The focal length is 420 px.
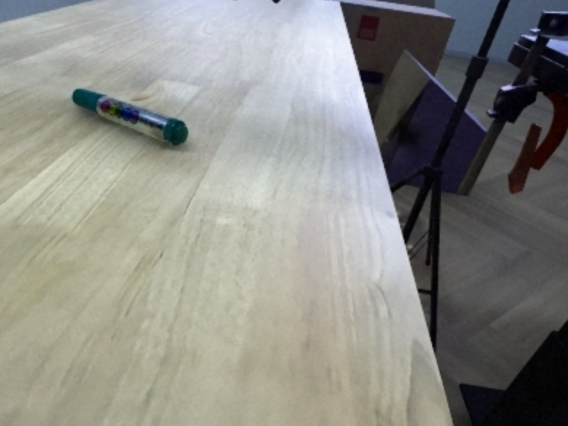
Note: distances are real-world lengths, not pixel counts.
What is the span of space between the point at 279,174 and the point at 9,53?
1.247ft

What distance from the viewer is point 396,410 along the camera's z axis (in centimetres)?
16.3

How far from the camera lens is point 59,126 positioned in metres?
0.336

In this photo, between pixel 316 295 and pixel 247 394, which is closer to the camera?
pixel 247 394

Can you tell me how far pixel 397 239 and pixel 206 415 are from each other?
0.170 meters

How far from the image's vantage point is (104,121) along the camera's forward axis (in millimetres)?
358

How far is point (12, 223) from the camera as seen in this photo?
220 millimetres

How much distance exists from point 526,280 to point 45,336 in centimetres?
166.9

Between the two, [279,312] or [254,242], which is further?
[254,242]

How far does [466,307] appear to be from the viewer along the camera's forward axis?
4.417ft

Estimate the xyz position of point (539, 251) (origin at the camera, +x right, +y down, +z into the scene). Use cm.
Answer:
(98.0, 16.2, 172.4)

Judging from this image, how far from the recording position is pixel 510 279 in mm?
1522

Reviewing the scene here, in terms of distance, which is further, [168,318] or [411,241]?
[411,241]

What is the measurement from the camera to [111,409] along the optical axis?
0.140 metres

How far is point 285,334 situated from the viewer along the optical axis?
187 millimetres

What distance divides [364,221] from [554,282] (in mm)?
1567

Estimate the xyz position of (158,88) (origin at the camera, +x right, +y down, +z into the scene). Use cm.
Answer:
(-13.5, -13.0, 45.5)
